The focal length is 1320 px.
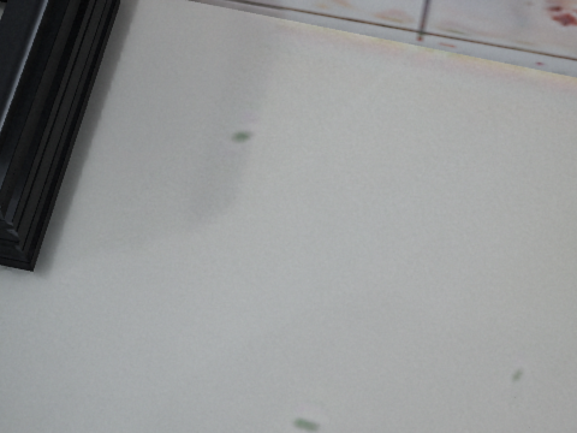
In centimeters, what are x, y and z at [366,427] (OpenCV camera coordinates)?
(3.7, 10.2, 63.9)

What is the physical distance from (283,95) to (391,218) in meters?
0.09

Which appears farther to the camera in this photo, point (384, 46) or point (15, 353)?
point (384, 46)

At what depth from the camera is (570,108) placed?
0.73 m

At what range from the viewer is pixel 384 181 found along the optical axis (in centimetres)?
70.1

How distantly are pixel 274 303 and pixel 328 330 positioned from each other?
0.03m

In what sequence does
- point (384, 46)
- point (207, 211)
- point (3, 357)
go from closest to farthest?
point (3, 357), point (207, 211), point (384, 46)

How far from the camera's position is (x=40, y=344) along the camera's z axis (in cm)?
64.9

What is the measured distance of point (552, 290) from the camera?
678mm

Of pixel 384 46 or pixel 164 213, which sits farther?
pixel 384 46

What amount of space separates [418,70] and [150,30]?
0.15m

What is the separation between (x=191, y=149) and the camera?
70.3cm

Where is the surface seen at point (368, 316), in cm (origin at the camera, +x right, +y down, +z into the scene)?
(4.0, 5.1, 66.5)

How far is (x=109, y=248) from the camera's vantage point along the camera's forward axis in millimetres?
674

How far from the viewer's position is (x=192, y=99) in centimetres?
71.7

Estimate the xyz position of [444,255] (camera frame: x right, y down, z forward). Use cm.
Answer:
(8.1, 2.0, 68.3)

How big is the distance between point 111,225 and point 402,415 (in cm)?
17.7

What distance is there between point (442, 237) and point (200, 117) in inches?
5.72

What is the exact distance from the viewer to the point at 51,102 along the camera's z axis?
2.137 feet

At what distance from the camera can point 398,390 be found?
0.65 metres

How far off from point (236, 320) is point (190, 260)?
4.0 centimetres

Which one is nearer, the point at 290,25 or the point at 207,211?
the point at 207,211

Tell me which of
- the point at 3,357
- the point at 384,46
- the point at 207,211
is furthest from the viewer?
the point at 384,46
